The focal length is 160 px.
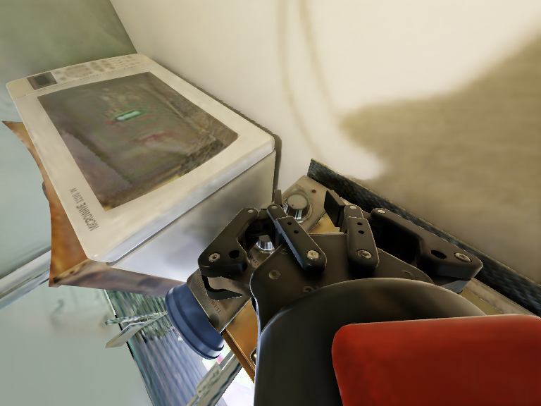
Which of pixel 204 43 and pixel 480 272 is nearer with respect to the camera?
pixel 480 272

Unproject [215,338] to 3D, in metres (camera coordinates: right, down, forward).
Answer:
(-0.070, 0.172, 0.198)

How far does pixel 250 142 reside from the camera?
257mm

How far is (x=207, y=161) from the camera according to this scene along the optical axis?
22.7 centimetres

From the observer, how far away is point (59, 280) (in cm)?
18.4

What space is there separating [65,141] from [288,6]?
35.8cm

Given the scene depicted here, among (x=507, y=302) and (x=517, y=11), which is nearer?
(x=517, y=11)

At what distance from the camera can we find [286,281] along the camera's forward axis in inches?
2.72

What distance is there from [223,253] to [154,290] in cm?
37.4

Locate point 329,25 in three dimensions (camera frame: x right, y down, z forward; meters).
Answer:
(0.057, -0.172, 0.151)

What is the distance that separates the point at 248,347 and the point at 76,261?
248 mm

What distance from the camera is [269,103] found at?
261 mm

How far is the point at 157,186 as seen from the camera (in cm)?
20.1

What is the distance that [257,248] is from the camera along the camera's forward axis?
0.644 feet

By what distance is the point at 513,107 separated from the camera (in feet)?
0.365

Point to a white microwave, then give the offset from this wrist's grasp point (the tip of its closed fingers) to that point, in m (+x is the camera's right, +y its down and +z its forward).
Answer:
[148,184], offset (-0.192, -0.019, 0.030)

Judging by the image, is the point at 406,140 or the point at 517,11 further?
the point at 406,140

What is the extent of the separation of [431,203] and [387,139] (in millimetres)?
94
